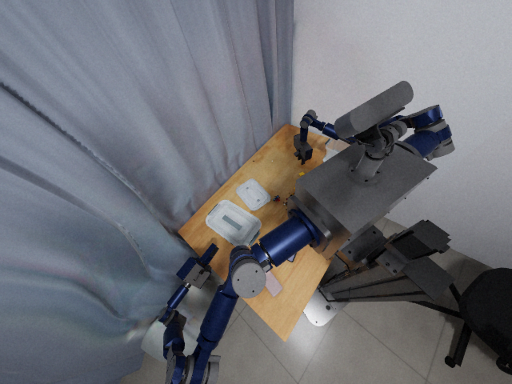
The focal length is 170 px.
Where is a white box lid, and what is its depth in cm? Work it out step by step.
Position in the image: (254, 202)
Edge pixels: (244, 201), (262, 186)
Apparent size = √((262 - 244)² + (201 - 186)²) = 23 px
Real size ≈ 18.0 cm
Depth = focal length · real size / apparent size = 170 · 18.0 / 23 = 133.0 cm
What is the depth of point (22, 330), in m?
0.548
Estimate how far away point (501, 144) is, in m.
0.870
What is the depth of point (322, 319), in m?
1.110
